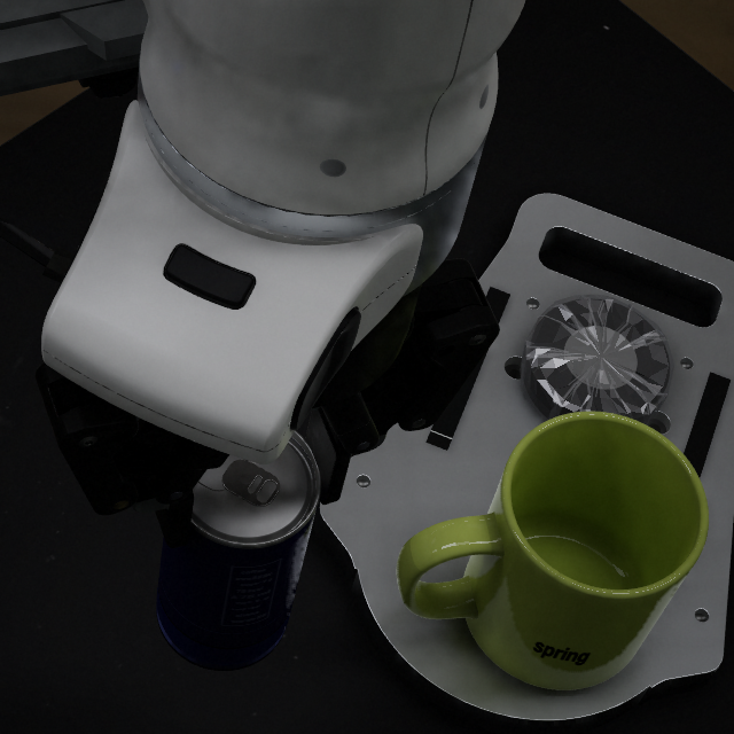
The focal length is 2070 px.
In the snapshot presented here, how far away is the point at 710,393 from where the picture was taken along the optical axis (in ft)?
3.236

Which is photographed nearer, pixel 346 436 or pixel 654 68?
pixel 346 436

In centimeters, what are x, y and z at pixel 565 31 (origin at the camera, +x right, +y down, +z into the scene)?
(10.8, -18.2, 112.5)

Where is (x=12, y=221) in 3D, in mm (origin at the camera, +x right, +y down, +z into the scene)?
(-172, -70, 1004)

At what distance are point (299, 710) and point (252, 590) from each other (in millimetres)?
194

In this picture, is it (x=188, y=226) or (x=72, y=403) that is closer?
(x=188, y=226)

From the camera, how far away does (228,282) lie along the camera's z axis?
1.608 ft

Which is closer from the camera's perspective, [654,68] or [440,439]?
[440,439]

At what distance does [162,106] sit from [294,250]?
46 millimetres

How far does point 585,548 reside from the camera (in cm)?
92.2

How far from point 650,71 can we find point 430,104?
2.209 feet

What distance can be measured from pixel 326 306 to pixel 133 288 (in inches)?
1.81

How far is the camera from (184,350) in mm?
487

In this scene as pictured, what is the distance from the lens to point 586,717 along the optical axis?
0.888 metres

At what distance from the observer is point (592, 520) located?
0.918 metres

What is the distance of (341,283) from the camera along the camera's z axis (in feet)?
1.617

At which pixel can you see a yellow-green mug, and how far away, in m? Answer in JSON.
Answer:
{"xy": [583, 569], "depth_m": 0.915}

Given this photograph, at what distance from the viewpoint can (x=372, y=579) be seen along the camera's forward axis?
907mm
